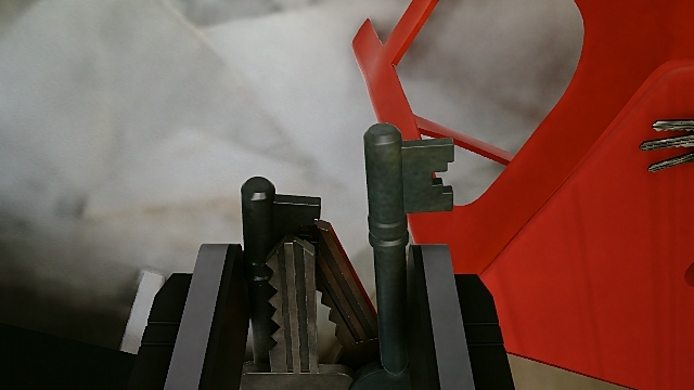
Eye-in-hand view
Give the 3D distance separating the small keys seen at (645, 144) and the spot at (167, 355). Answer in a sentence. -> The small keys seen at (645, 144) and the spot at (167, 355) are 302 millimeters apart.
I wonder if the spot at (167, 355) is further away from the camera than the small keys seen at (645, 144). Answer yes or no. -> no
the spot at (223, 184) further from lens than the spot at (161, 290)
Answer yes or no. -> yes
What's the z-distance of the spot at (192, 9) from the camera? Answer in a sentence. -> Measured from the camera, the spot at (192, 9) is 738 millimeters away.
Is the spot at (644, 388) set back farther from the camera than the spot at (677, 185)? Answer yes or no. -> yes
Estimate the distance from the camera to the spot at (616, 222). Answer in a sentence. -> From where the picture was taken, the spot at (616, 222) is about 366 millimeters away.
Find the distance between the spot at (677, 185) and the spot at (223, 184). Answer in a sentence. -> Measured in 3D, the distance from the spot at (677, 185) to the spot at (223, 184) is 694 millimeters.
